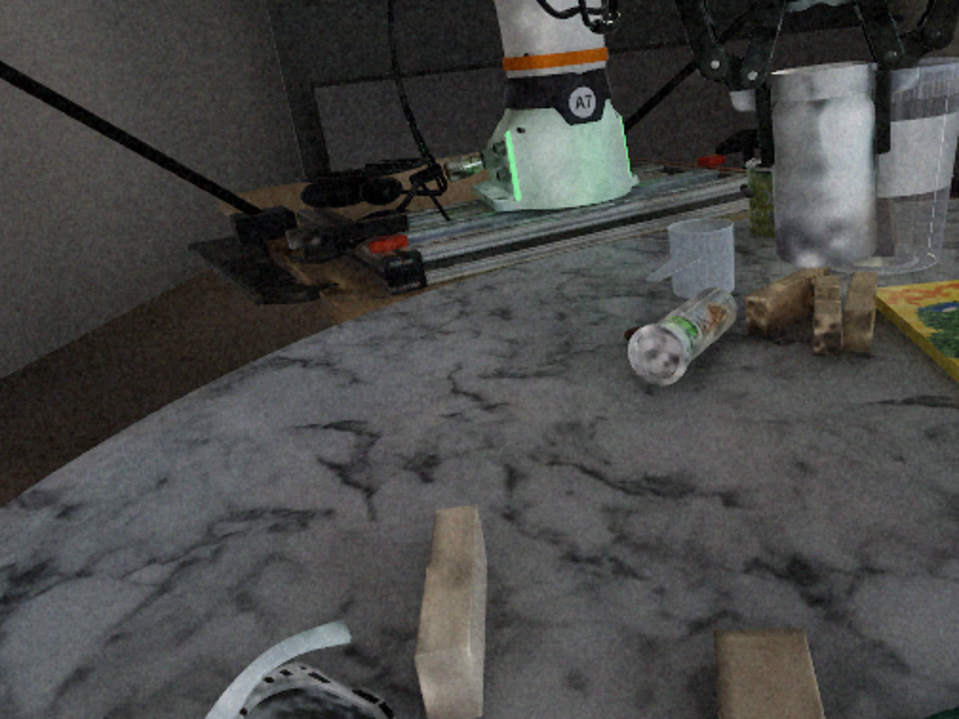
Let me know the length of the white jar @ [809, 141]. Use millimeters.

About 81 millimetres.

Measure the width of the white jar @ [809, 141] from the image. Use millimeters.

That'd be about 48 millimetres.

